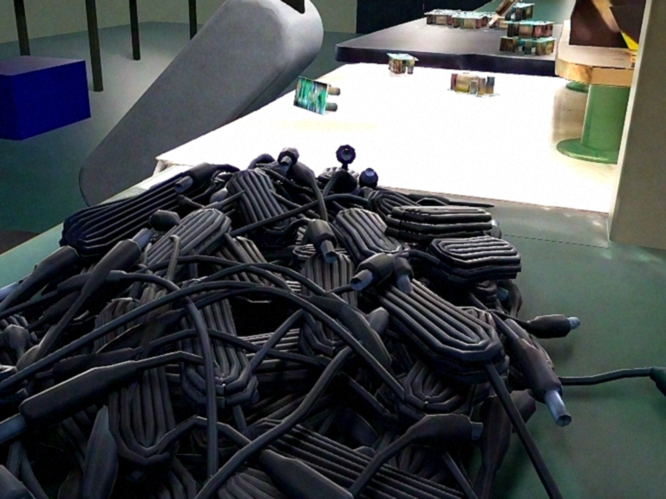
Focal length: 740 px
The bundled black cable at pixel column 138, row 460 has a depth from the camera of 21.0 centimetres.
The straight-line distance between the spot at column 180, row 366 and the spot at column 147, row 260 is 8.0 centimetres.
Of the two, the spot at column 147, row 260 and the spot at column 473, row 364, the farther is the spot at column 147, row 260.
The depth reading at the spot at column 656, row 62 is 42.7 centimetres.
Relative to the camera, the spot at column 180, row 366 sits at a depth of 24.9 centimetres.
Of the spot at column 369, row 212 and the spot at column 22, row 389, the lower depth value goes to the spot at column 22, row 389.
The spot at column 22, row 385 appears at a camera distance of 22.9 centimetres.
